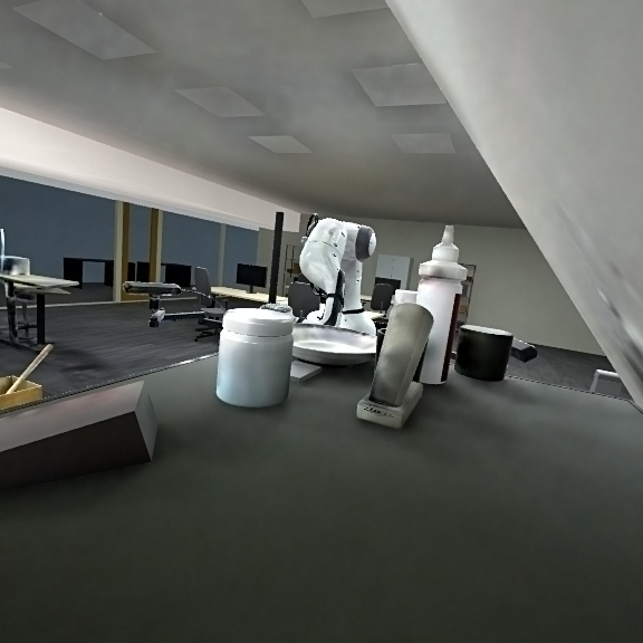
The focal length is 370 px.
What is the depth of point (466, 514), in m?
0.193
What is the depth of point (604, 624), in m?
0.138
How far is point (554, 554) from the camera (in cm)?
17.2
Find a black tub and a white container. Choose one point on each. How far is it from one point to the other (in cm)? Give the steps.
Black tub: pixel (474, 349), depth ≈ 45.0 cm
White container: pixel (266, 354), depth ≈ 28.6 cm
Gap across the image ≈ 22.1 cm
Depth gap = 45.0 − 28.6 = 16.4 cm
Total distance = √(gap across the image² + depth gap²) = √(22.1² + 16.4²) = 27.5 cm
